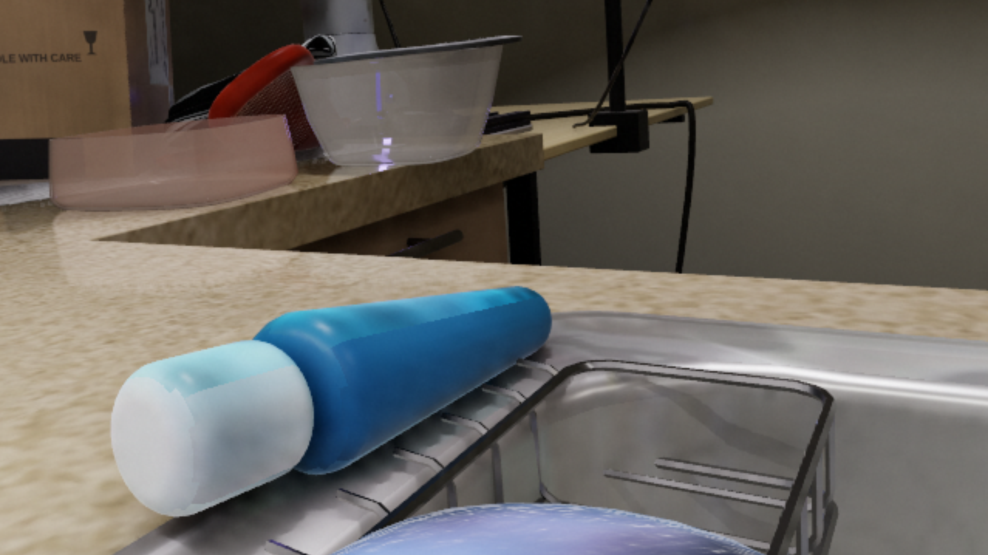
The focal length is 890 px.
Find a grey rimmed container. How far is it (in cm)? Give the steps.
Pixel: (347, 125)
Edge pixels: (307, 120), (493, 101)
Size in the image = sqrt((493 - 307)**2 + (120 - 101)**2) = 187 px
True size ~ 16.2 cm
Distance from the camera = focal length * true size / size in the image = 890 * 16.2 / 187 = 77.1 cm
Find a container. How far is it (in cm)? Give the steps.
Pixel: (91, 184)
Edge pixels: (49, 178), (295, 154)
Size in the image = sqrt((295 - 49)**2 + (178 - 154)**2) = 247 px
True size ~ 16.7 cm
Distance from the camera = focal length * true size / size in the image = 890 * 16.7 / 247 = 60.2 cm
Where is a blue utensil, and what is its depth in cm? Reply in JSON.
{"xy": [221, 410], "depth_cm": 14.3}
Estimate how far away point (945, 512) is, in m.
0.191
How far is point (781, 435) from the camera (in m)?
0.207
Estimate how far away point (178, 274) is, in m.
0.376
